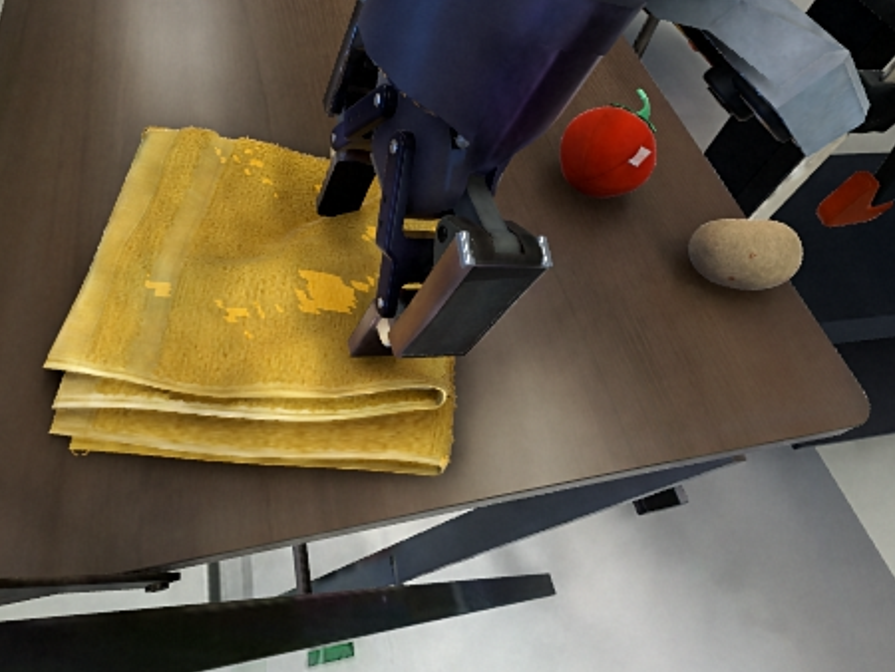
The beige potato at (760, 239) measures 3.8 centimetres across.
The red tomato at (601, 150) and the beige potato at (760, 239) sit about 9.4 centimetres from each other.
